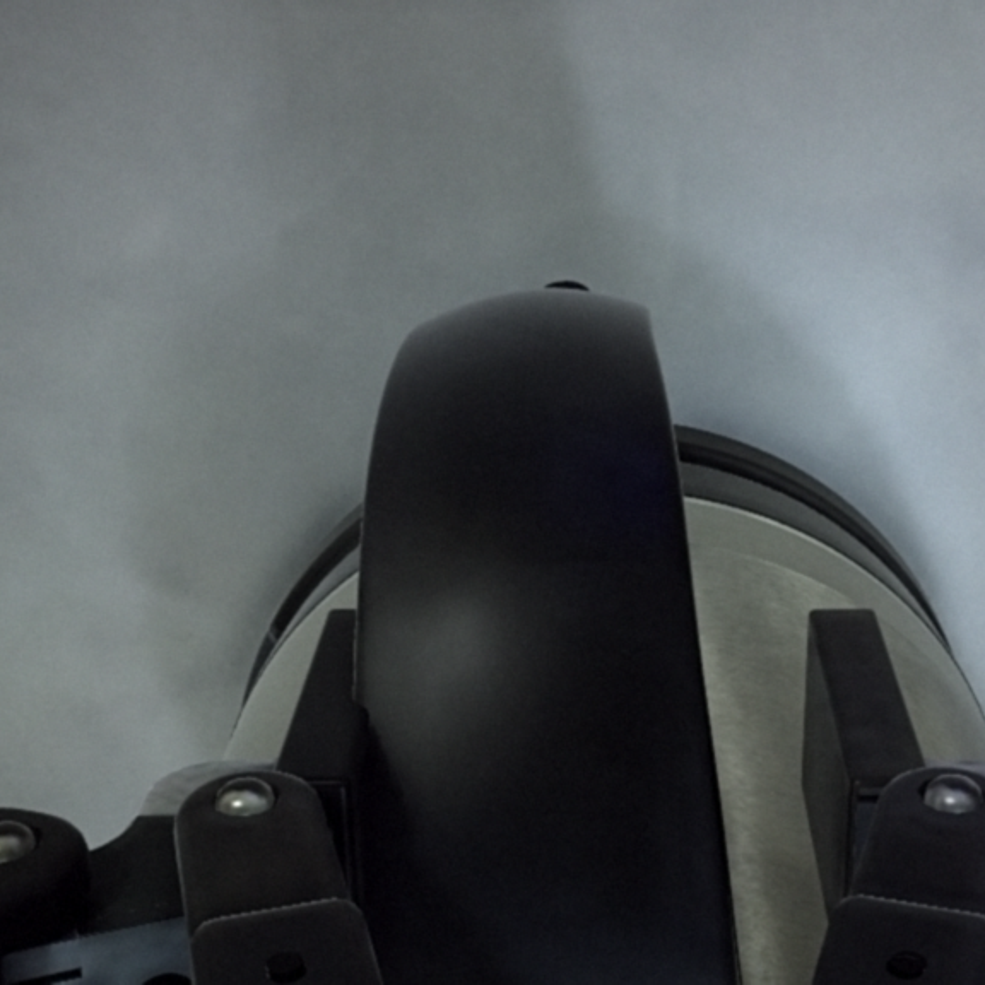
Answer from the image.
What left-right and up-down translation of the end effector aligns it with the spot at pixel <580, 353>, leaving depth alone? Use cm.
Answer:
0.3 centimetres to the left and 3.4 centimetres up.
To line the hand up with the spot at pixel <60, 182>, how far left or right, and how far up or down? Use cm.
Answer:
11.1 centimetres to the left and 2.0 centimetres up.
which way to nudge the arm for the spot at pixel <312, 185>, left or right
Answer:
Left.
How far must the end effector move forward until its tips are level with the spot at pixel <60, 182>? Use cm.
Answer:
18.0 centimetres.
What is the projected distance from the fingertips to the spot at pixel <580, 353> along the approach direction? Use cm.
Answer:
1.2 centimetres.
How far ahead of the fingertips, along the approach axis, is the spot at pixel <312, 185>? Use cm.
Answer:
18.0 centimetres.
